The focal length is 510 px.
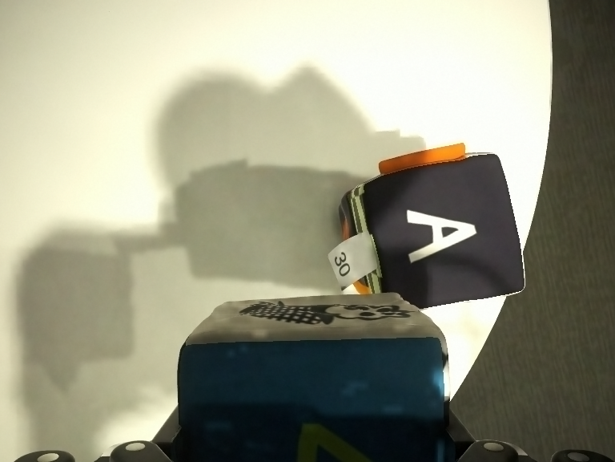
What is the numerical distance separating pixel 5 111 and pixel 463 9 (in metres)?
0.391

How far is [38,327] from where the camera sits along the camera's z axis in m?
0.425

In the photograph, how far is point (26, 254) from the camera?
1.395 ft

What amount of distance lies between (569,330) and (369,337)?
3.880 feet

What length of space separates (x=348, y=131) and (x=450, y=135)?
85 mm

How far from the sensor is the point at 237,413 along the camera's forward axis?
5.75 inches

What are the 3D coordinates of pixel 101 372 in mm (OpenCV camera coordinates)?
(-171, 117, 425)

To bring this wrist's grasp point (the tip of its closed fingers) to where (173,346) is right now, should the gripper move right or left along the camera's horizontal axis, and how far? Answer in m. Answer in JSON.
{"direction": "left", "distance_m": 0.113}

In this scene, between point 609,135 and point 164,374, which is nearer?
point 164,374

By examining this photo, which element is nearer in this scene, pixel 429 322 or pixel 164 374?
pixel 429 322

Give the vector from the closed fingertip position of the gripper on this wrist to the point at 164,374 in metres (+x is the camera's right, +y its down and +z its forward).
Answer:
(-0.120, 0.051, 0.244)

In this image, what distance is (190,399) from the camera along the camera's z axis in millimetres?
145

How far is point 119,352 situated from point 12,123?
0.211 m

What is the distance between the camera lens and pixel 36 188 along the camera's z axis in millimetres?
425

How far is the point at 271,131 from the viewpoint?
0.425 metres

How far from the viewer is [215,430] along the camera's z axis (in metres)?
0.146

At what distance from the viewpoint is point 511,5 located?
0.425 metres

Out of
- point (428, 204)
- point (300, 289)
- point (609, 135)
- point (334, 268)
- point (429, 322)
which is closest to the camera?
point (429, 322)

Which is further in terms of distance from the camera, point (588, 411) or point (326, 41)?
point (588, 411)

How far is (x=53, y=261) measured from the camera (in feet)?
1.395

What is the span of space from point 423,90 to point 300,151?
0.114 meters

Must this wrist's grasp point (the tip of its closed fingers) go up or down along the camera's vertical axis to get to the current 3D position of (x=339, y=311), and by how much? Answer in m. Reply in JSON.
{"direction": "up", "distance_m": 0.041}

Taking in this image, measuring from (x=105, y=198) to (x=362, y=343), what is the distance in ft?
1.120

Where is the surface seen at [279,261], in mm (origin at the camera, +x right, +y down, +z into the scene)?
(-24, 26, 424)

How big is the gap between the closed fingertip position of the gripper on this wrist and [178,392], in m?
0.055

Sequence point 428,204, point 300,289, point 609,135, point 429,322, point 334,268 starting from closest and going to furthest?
point 429,322 < point 334,268 < point 428,204 < point 300,289 < point 609,135

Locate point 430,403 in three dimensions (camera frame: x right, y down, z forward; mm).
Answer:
(35, 49, 144)
